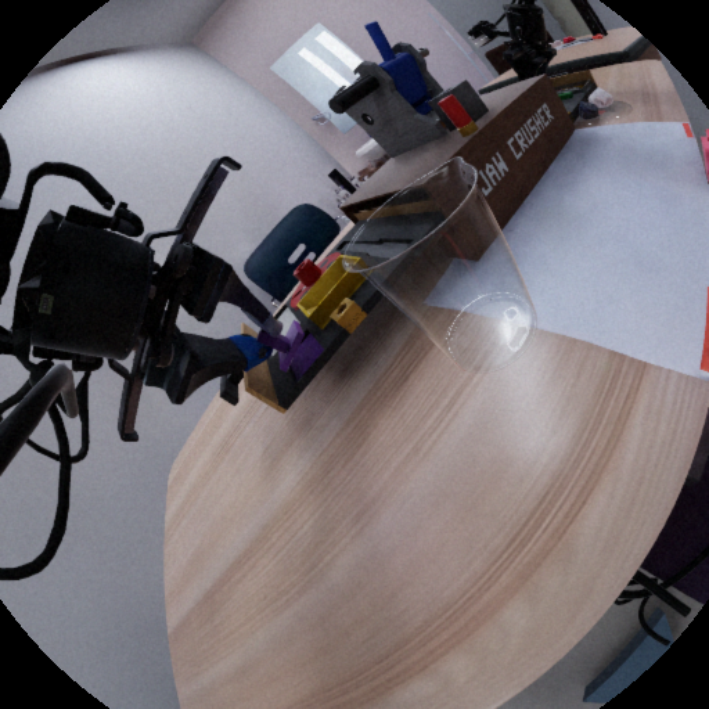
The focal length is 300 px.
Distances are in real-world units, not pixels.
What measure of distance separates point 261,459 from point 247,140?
1995 mm

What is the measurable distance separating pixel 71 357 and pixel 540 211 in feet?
1.07

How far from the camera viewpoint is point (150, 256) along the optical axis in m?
0.10

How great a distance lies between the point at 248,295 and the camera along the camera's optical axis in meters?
0.15

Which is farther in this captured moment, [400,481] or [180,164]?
[180,164]

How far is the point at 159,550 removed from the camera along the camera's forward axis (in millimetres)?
599

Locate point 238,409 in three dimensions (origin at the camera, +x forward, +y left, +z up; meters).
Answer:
(0.404, 0.168, -0.079)

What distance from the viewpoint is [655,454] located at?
6.8cm

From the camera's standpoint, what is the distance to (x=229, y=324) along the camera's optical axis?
106.2 centimetres

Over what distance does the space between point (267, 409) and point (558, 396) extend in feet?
0.97

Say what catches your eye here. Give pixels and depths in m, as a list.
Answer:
- purple plate (287,348): 0.194 m
- clear beaker (478,303): 0.118 m

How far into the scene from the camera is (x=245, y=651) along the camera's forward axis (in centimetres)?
13.2

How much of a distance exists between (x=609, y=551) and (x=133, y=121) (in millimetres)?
1923

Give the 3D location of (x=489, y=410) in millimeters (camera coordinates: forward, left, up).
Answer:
(142, -70, -29)

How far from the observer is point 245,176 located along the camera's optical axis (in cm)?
137.3

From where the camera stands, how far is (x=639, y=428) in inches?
3.11

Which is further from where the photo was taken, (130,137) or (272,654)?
(130,137)

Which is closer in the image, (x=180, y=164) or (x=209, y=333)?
(x=209, y=333)
